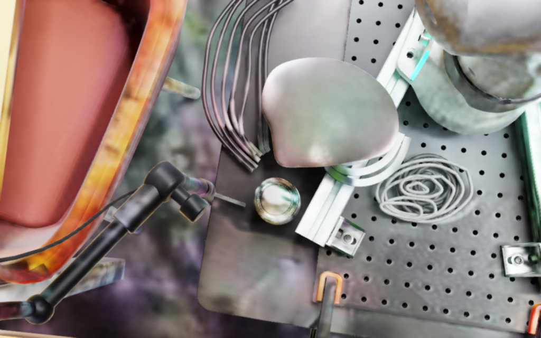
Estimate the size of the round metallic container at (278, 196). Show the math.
Physical size ≈ 5.5 cm
Opposite edges: (260, 217), (293, 184)
Apparent size = sqrt((293 - 260)^2 + (217 - 184)^2) = 47 px
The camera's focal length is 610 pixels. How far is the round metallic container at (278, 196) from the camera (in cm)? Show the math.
Depth = focal length * physical size / apparent size = 610 * 5.5 / 47 = 71.4 cm
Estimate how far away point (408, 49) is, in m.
0.736
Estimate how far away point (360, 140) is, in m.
0.695
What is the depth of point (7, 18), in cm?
84.3
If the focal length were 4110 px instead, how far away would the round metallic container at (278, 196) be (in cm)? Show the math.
Depth = focal length * physical size / apparent size = 4110 * 5.5 / 47 = 481.0 cm
